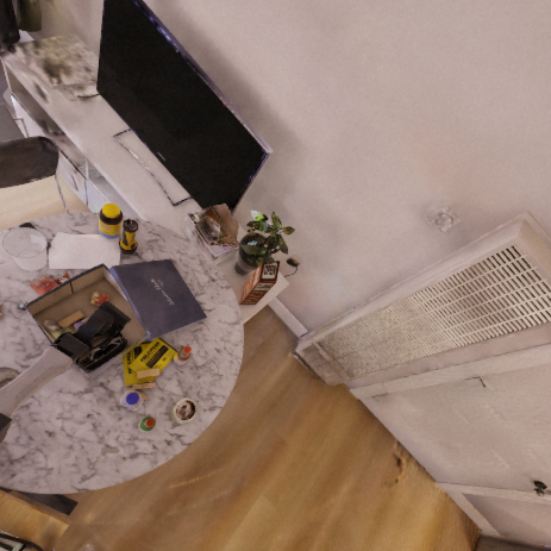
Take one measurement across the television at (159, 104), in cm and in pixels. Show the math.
Actual size ≈ 95.2 cm
Endpoints: (101, 37), (241, 199)
Apparent size = sqrt((241 - 101)^2 + (199 - 37)^2) = 214 px
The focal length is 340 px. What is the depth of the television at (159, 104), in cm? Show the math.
Distance from the camera = focal length * actual size / apparent size = 340 * 95.2 / 214 = 151.3 cm
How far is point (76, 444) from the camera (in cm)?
112.4
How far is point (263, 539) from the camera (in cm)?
193.9
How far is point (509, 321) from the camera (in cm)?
131.0
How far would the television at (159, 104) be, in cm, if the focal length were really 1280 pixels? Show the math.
Distance from the camera = focal length * actual size / apparent size = 1280 * 95.2 / 214 = 569.4 cm
